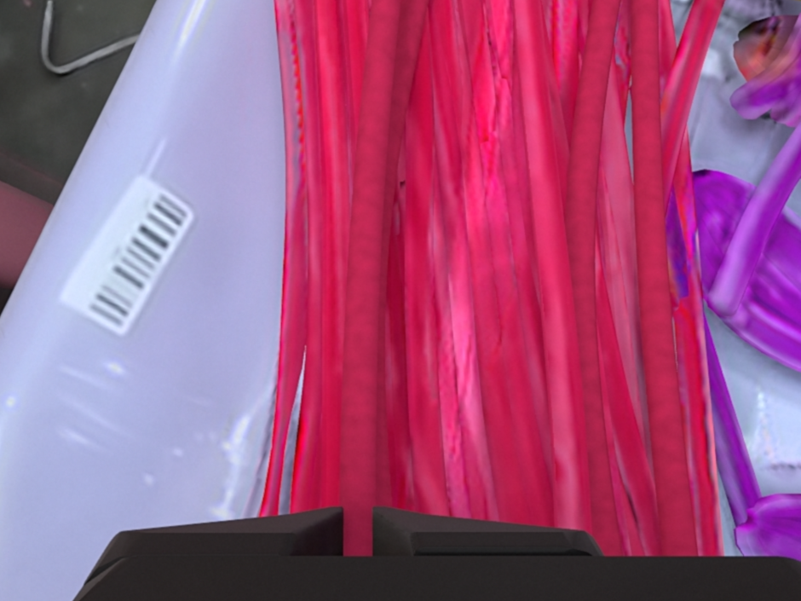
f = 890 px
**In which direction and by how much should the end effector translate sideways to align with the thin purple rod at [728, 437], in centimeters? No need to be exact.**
9 to the right

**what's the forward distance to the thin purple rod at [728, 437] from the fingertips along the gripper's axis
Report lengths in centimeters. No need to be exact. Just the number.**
5

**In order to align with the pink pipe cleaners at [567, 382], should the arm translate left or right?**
right

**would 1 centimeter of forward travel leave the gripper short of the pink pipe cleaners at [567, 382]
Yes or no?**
Yes.

